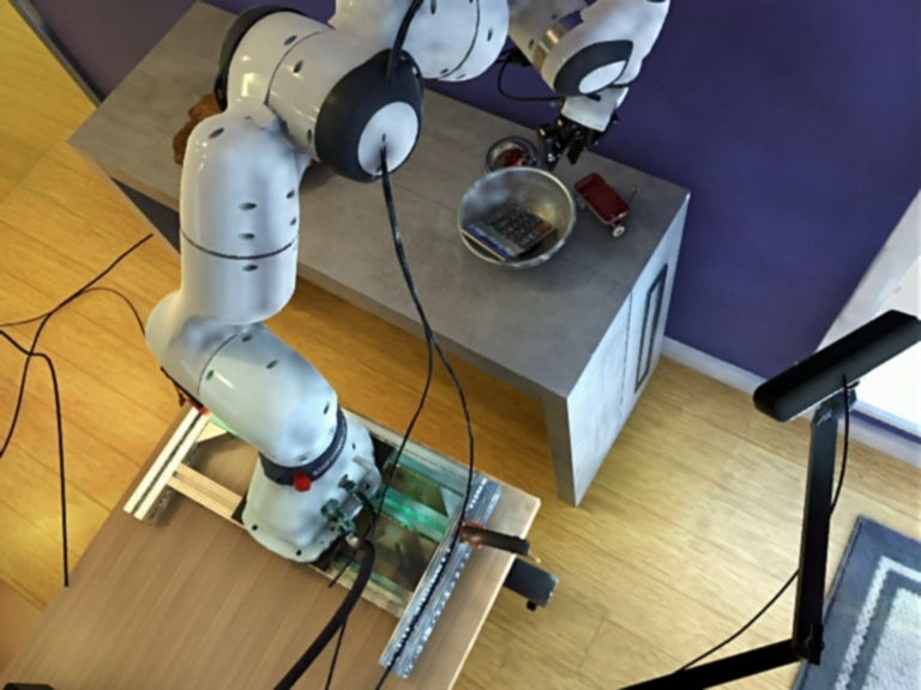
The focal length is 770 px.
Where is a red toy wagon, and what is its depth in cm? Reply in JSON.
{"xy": [601, 195], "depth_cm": 134.3}
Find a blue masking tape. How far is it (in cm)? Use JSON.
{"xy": [515, 139], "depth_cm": 141.5}
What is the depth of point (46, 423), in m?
2.23
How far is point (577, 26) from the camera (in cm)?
92.4
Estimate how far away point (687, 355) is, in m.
1.95
